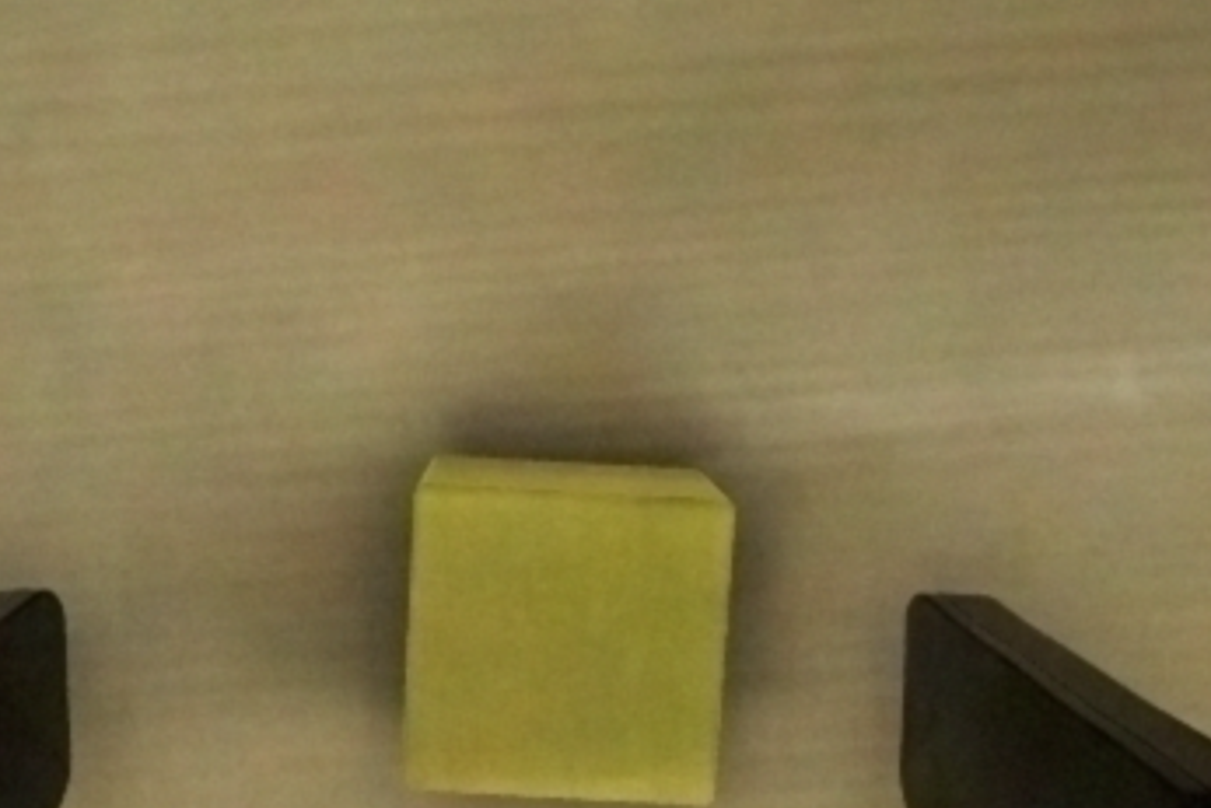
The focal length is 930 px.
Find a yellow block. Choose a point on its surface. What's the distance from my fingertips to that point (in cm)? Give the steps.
Where the fingertips would meet: at (487, 649), depth: about 10.0 cm
Yellow block: at (512, 687), depth: about 8.9 cm
Forward = object depth - fingertip depth = 8.9 - 10.0 = -1.1 cm
Right of the fingertips: about 0.3 cm
Down from the fingertips: about 0.1 cm
Distance = sqrt(forward^2 + right^2 + down^2) = sqrt((-1.1)^2 + 0.3^2 + 0.1^2) = 1.1 cm
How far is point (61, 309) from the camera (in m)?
0.10
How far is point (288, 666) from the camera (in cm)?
10.8
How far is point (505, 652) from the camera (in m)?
0.09
